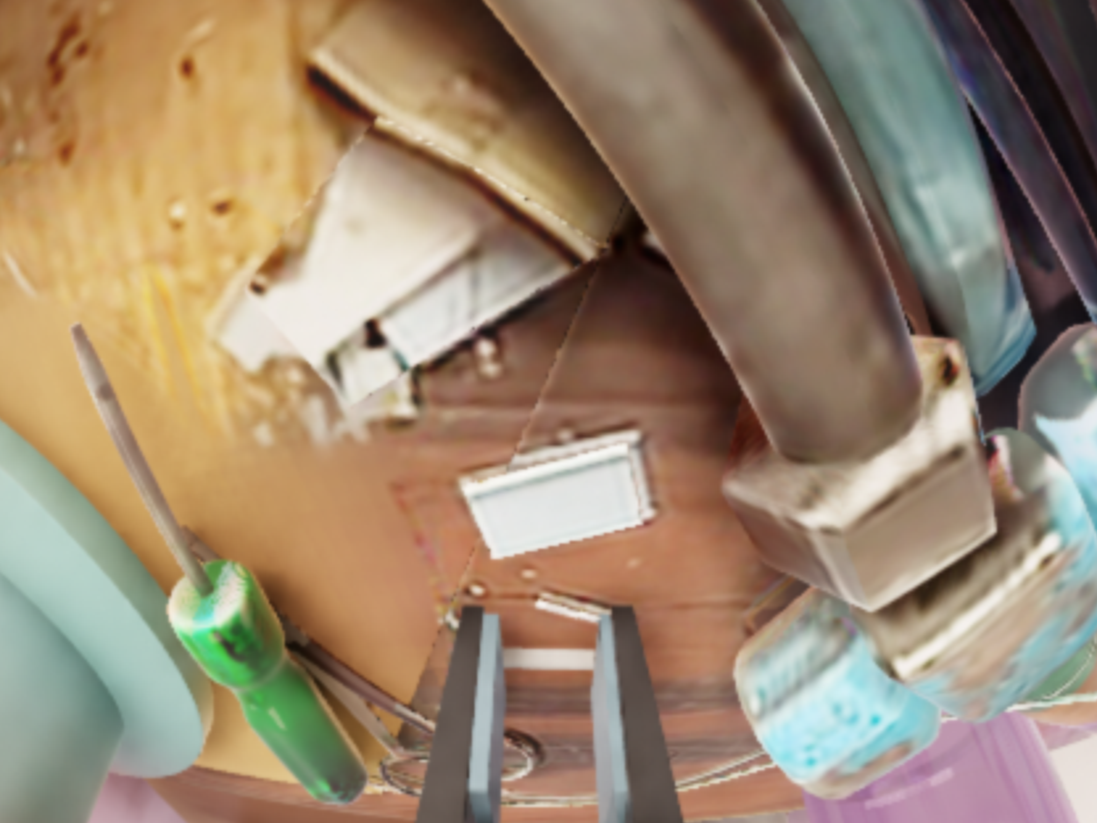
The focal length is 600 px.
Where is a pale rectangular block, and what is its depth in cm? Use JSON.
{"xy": [568, 484], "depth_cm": 9.6}
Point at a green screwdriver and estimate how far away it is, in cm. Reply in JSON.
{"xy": [267, 679], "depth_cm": 10.2}
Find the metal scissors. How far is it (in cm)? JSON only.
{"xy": [352, 689], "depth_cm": 12.8}
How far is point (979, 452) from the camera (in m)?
0.06
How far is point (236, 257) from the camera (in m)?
0.07
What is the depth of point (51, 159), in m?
0.06
